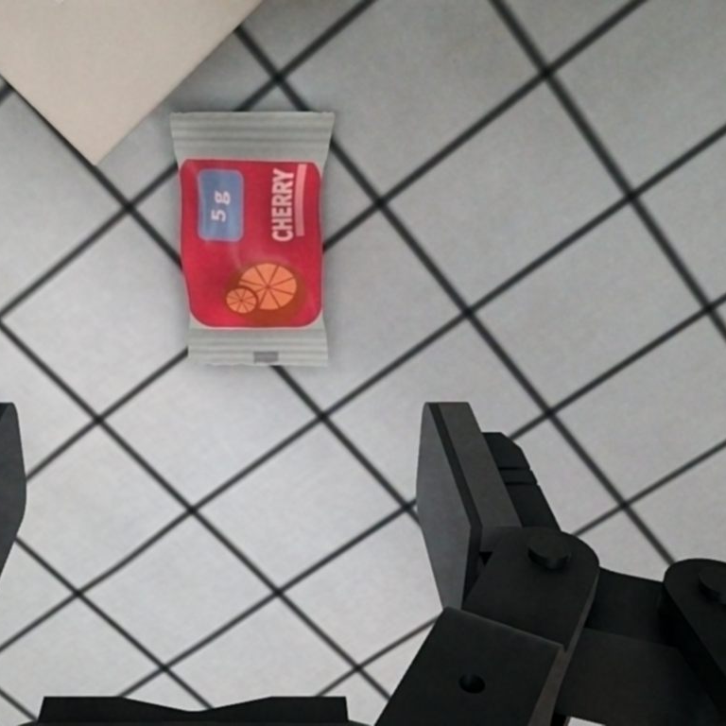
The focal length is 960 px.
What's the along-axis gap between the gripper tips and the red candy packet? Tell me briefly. Around 0.083 metres forward.
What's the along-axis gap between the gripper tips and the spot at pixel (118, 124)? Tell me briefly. Around 0.036 metres forward.
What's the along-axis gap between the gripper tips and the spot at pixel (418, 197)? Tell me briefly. Around 0.088 metres forward.
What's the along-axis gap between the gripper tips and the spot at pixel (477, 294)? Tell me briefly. Around 0.088 metres forward.
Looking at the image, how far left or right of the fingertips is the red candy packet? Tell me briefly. 0.009 metres right, approximately.
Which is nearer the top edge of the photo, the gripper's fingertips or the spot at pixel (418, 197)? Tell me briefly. The spot at pixel (418, 197) is nearer the top of the photo than the gripper's fingertips.
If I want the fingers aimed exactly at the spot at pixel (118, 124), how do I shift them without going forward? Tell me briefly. The offset is 0.019 metres left and 0.047 metres up.
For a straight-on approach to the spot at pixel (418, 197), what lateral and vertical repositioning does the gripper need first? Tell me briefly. You'd go 0.045 metres right and 0.018 metres up.
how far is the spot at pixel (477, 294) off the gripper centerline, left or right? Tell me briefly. It's 0.062 metres right.
